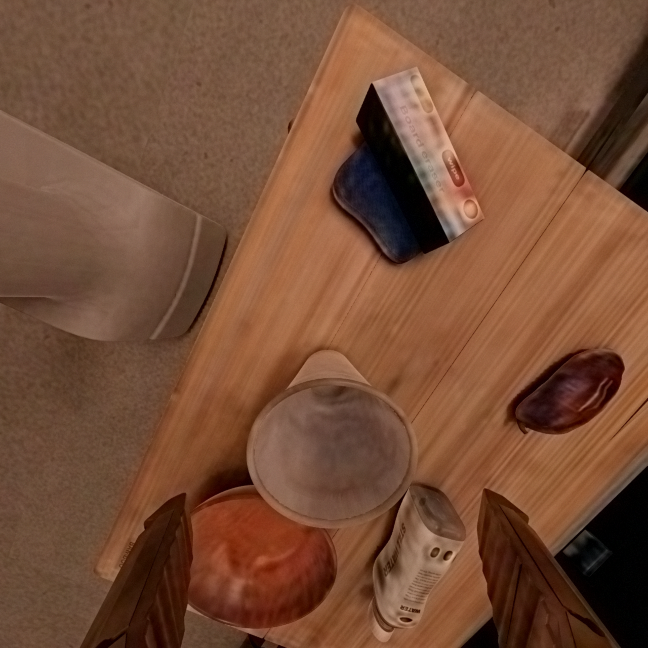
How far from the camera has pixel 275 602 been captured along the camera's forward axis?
26.8 centimetres

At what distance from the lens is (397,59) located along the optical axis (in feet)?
0.63

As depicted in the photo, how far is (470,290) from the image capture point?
0.23m

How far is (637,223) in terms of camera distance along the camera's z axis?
0.22 m

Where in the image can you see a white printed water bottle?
[426,547]

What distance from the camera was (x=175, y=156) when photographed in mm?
597

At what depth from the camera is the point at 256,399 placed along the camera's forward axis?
25.3cm

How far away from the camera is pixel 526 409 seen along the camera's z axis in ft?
0.77

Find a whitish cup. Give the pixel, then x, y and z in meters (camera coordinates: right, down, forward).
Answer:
(324,471), at (0.001, 0.121, 0.159)

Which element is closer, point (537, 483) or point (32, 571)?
point (537, 483)

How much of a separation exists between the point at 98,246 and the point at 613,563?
3.201ft

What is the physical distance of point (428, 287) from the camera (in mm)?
229

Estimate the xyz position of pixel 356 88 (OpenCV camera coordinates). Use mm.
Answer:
(32, -236, 195)

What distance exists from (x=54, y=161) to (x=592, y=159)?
1358 millimetres

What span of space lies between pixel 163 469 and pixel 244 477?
0.11 m

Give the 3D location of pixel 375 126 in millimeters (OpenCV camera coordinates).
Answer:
(46, -175, 173)

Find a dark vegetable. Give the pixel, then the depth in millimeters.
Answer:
[578,382], 217 millimeters

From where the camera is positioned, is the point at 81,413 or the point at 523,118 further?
the point at 81,413

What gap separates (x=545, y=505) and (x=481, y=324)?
0.30 metres

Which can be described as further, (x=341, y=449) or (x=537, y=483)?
(x=537, y=483)
